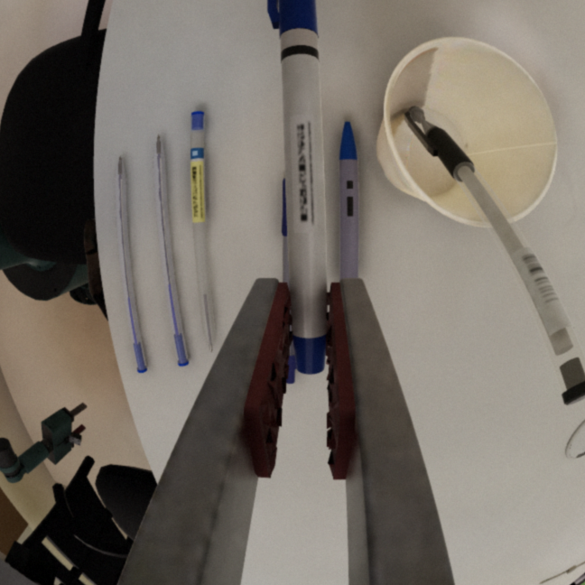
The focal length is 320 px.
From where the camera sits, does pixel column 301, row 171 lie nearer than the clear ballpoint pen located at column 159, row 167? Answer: yes
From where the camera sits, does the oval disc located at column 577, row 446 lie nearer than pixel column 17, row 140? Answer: yes
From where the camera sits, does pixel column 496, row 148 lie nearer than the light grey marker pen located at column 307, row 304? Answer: no
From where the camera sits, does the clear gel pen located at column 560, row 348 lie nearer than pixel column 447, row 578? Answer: no
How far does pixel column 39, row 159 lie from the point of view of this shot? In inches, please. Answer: 16.9 in
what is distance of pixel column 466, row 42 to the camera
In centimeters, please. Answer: 7.4 cm
